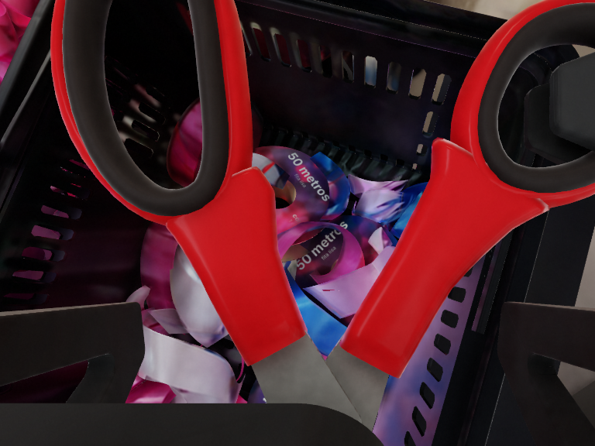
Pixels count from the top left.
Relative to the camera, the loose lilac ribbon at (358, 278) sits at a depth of 34.7 centimeters.
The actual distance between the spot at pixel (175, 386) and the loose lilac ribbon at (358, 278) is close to 16.3 centimeters.
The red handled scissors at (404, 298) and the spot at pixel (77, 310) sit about 6.2 centimeters from each other.
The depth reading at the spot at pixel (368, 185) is 39.6 centimeters.
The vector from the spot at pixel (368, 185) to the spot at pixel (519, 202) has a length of 31.2 centimeters.
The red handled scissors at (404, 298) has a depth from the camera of 8.5 centimeters.
